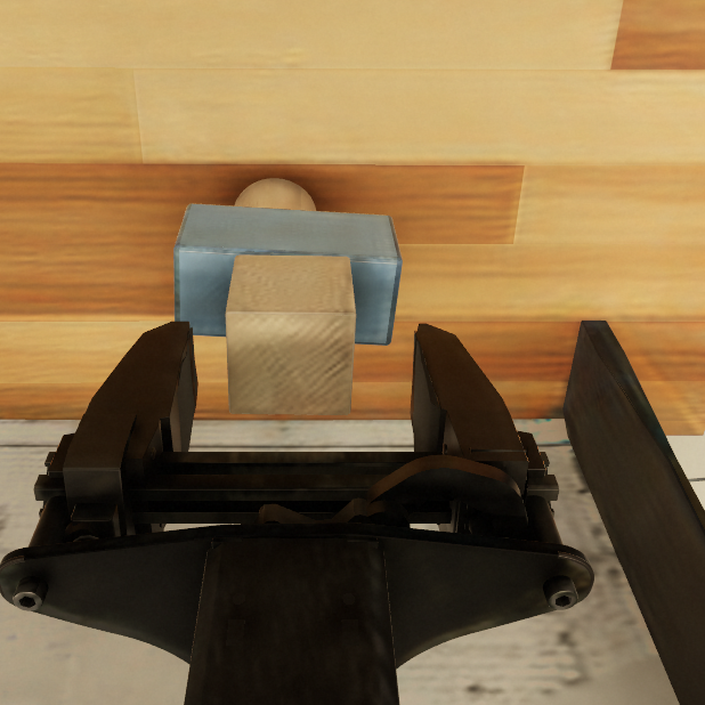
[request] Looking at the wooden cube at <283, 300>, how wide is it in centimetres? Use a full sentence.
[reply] Edge to edge, the wooden cube at <283, 300> spans 3.0 centimeters.
